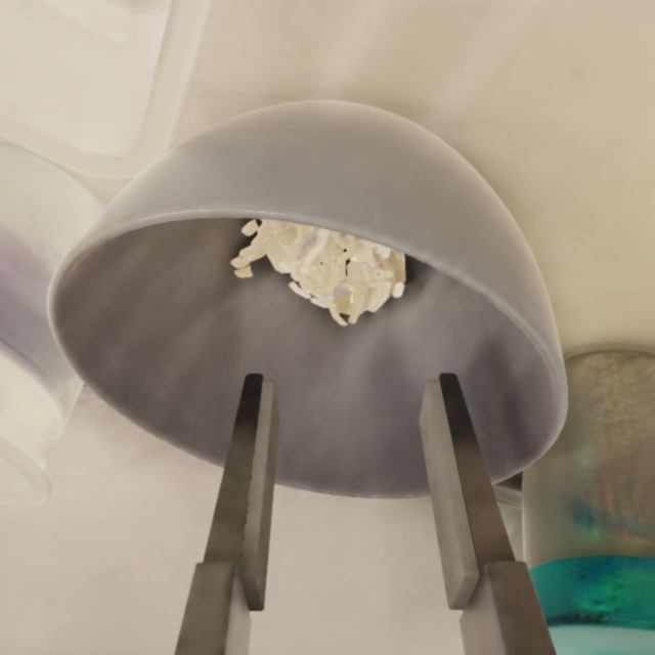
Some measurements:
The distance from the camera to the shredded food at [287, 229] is 190 mm.
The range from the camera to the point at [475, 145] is 173 mm.
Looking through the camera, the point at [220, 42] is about 162 mm away.
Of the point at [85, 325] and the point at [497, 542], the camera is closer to the point at [497, 542].
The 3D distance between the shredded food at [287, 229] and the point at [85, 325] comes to 75 mm.
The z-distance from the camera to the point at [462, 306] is 201 mm.
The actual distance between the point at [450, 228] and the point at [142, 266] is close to 116 mm.
